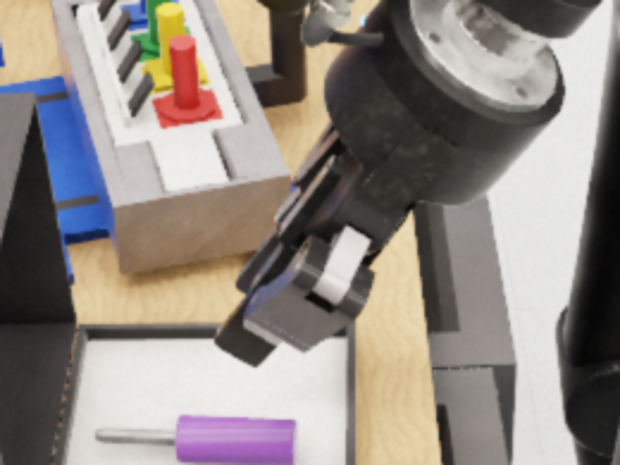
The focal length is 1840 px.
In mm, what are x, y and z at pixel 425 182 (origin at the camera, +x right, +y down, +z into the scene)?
(41, -18, 648)

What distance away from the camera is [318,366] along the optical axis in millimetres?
826

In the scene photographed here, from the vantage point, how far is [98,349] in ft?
2.756

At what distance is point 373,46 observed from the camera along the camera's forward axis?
642 mm

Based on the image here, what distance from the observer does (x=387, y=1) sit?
2.107 feet

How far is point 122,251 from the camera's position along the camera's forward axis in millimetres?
871

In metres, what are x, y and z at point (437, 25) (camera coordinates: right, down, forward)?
(0.044, -0.072, 0.640)

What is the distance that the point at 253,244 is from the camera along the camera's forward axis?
889mm

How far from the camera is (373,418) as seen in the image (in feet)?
2.651

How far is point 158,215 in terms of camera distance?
2.835ft

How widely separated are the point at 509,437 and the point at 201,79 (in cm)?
23.7

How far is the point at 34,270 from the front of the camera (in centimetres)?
82.2

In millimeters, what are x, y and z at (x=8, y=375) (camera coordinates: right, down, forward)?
(-135, 64, 814)

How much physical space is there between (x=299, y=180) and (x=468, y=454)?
16.8cm
